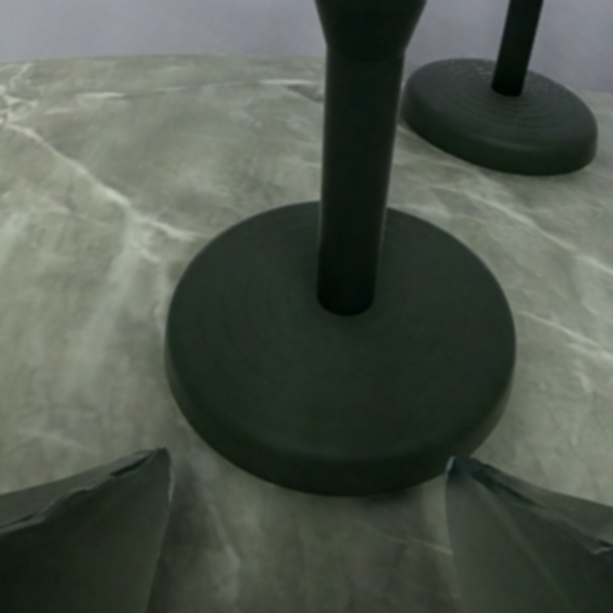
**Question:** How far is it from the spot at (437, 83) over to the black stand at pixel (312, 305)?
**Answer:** 17.7 cm

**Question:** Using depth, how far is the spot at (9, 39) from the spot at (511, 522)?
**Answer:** 51.3 cm

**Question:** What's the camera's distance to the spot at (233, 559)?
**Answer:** 13.3 cm

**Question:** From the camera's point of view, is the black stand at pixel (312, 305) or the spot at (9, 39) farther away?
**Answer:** The spot at (9, 39)

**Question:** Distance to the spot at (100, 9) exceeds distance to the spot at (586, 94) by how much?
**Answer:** 6.2 cm

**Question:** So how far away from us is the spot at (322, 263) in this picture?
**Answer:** 15.4 cm

